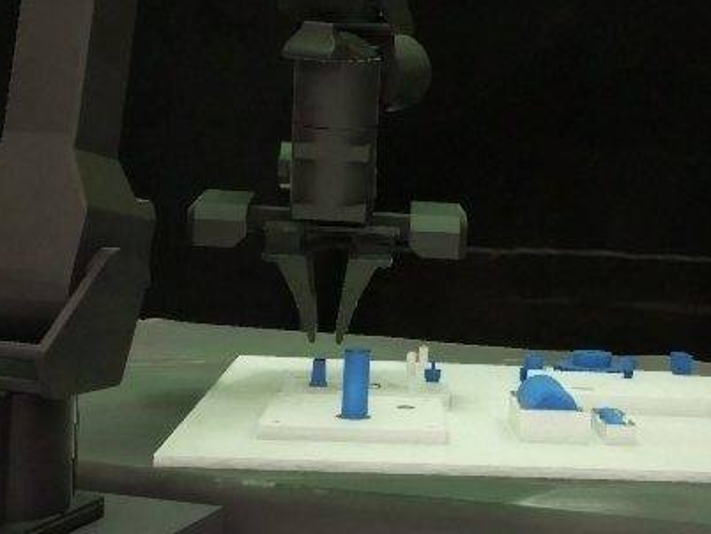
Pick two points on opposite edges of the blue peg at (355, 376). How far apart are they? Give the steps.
Real size ≈ 4.3 cm
Endpoints: (354, 418), (357, 346)
Size in the image = sqrt((357 - 354)^2 + (418 - 346)^2) = 72 px
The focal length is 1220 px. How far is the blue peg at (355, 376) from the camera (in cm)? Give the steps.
Distance from the camera = focal length * real size / size in the image = 1220 * 4.3 / 72 = 72.9 cm
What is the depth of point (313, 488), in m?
0.620
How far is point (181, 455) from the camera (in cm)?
65.1
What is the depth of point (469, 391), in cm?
90.8
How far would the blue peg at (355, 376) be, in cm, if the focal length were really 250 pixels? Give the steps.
Distance from the camera = focal length * real size / size in the image = 250 * 4.3 / 72 = 14.9 cm
